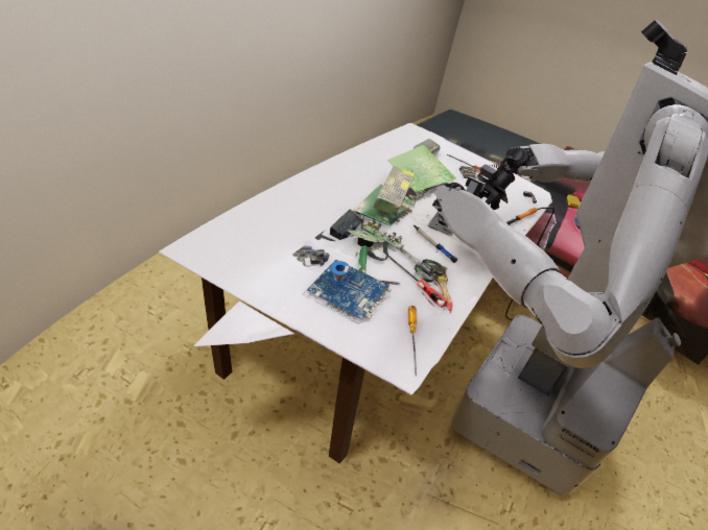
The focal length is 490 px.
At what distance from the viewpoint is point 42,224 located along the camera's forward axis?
1549 mm

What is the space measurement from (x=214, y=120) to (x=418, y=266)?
1292 mm

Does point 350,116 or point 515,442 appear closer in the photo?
point 515,442

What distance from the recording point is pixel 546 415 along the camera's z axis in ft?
4.569

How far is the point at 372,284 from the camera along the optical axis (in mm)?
1200

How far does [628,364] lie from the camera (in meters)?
1.238

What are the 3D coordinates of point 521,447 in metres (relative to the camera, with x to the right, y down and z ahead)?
(0.520, 0.564, 1.374)

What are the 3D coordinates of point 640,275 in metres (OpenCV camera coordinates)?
(0.457, 0.004, 0.687)

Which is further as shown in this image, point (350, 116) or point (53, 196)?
point (350, 116)

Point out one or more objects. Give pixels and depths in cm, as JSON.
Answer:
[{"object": "blue circuit board", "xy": [363, 290], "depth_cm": 118.4}]

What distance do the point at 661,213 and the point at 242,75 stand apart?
1.865 metres

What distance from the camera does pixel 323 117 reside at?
2.733 metres

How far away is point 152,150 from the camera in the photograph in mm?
1863

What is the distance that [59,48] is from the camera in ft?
4.247

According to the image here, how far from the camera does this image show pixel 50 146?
4.749ft

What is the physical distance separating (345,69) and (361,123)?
50.5 cm

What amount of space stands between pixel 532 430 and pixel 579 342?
0.779m

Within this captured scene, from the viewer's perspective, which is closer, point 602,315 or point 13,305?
point 602,315
